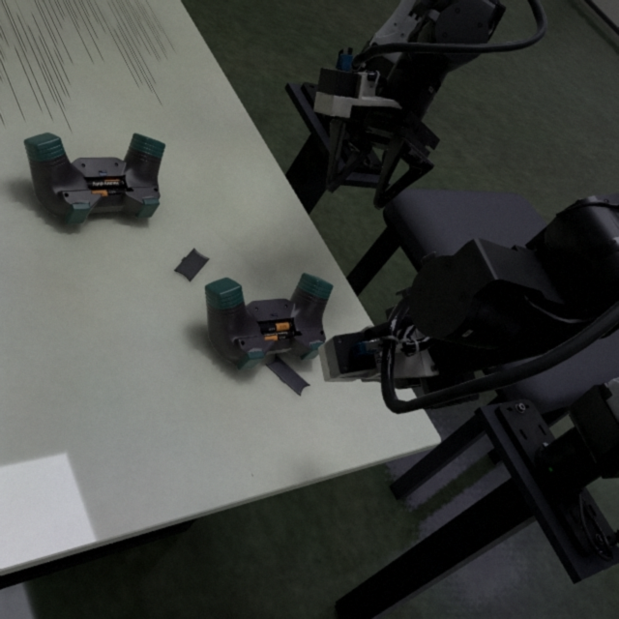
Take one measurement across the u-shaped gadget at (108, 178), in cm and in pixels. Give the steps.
True span ≈ 14.0 cm
Opposite edges: (32, 178), (157, 178)
Span in pixels = 157 - 32 = 125 px
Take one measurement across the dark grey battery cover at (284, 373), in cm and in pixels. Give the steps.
True span ≈ 4.5 cm
Opposite edges: (272, 361), (302, 389)
Span in pixels = sqrt((302 - 272)^2 + (389 - 361)^2) = 41 px
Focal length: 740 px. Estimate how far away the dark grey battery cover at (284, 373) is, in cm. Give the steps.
Depth = focal length * true span / span in pixels = 740 * 4.5 / 41 = 81.2 cm
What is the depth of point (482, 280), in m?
0.47
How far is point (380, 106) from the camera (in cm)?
80.1
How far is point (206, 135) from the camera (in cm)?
101.1
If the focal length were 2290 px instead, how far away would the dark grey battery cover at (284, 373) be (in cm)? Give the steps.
Depth = focal length * true span / span in pixels = 2290 * 4.5 / 41 = 251.3 cm
